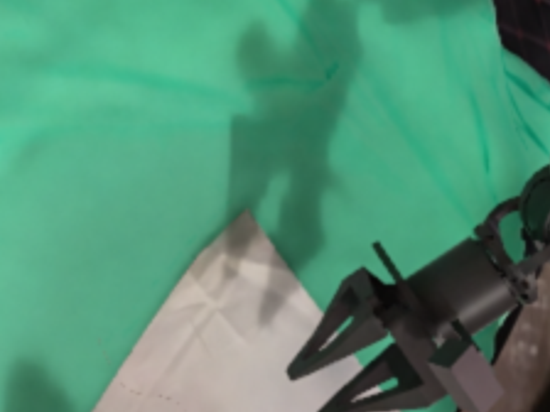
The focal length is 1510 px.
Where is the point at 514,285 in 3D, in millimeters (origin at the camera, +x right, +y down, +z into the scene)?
(157, 52, 989)

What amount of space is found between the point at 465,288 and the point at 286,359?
7.04 inches

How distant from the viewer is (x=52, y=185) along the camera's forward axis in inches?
39.00

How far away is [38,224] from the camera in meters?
0.98

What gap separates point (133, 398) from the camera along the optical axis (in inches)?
40.00

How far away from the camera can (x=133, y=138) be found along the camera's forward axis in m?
1.04

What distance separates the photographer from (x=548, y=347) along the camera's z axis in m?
2.63

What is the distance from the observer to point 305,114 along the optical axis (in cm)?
115.9

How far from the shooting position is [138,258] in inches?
40.71

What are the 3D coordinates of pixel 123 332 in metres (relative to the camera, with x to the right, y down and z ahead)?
(-0.102, 0.085, 1.019)

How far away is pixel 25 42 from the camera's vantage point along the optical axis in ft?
3.17

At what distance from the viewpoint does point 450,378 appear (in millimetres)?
932

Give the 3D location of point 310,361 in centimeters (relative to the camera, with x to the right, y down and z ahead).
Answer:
(2.4, 10.4, 100.6)
